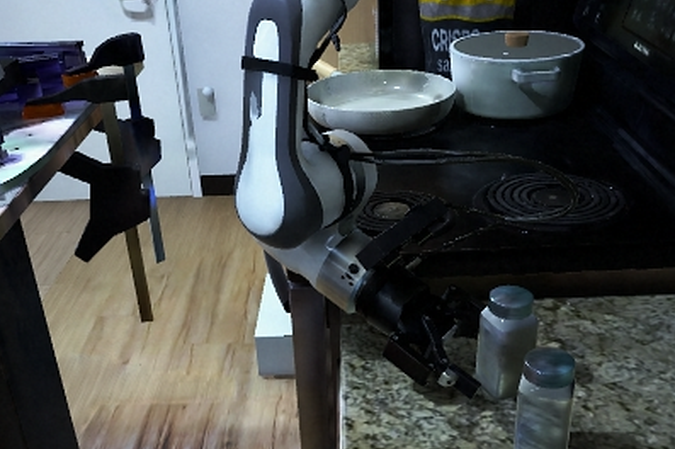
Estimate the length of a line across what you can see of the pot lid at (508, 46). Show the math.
Real size ~ 24.4 cm
Edges: (450, 46), (584, 46)
Apparent size = 584 - 450 = 134 px
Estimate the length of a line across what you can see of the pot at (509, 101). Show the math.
Real size ~ 21.7 cm
Edges: (454, 84), (574, 86)
Apparent size = sqrt((574 - 454)**2 + (86 - 84)**2) = 120 px
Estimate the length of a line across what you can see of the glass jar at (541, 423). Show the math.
Real size ~ 4.8 cm
Edges: (515, 421), (569, 427)
Apparent size = sqrt((569 - 515)**2 + (427 - 421)**2) = 54 px
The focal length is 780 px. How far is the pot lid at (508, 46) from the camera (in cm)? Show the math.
Depth = focal length * real size / apparent size = 780 * 24.4 / 134 = 142.0 cm
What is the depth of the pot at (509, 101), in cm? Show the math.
Depth = focal length * real size / apparent size = 780 * 21.7 / 120 = 141.1 cm
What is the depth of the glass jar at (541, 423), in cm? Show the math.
Depth = focal length * real size / apparent size = 780 * 4.8 / 54 = 69.3 cm
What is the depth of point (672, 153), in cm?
116.3
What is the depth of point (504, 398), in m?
0.833
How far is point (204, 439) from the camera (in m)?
2.097
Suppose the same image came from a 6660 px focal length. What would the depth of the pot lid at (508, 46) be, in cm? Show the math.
Depth = focal length * real size / apparent size = 6660 * 24.4 / 134 = 1212.7 cm
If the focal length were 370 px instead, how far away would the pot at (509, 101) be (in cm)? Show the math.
Depth = focal length * real size / apparent size = 370 * 21.7 / 120 = 66.9 cm
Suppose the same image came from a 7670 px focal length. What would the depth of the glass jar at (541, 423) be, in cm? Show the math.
Depth = focal length * real size / apparent size = 7670 * 4.8 / 54 = 681.8 cm
